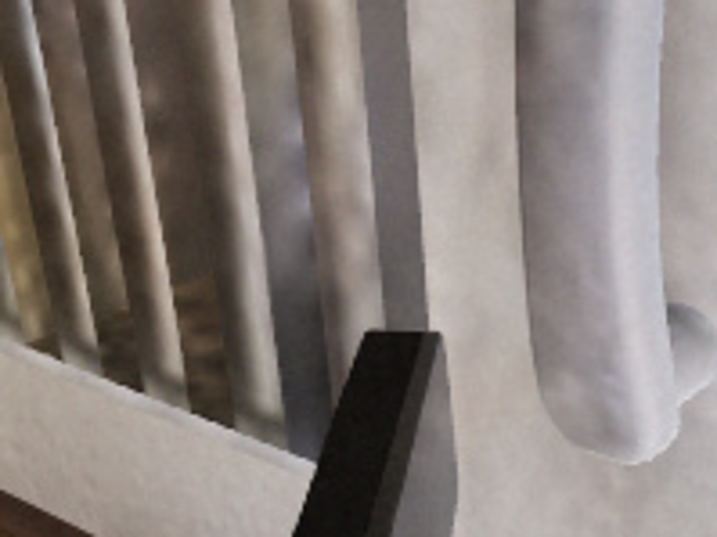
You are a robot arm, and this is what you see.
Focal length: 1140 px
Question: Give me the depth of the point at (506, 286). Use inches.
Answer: approximately 7.7 in

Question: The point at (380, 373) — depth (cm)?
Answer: approximately 10.1 cm

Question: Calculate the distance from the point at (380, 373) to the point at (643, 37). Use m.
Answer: approximately 0.055 m

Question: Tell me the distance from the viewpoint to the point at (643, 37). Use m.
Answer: approximately 0.130 m

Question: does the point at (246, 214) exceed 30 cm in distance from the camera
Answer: no

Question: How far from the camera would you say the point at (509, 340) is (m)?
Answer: approximately 0.198 m

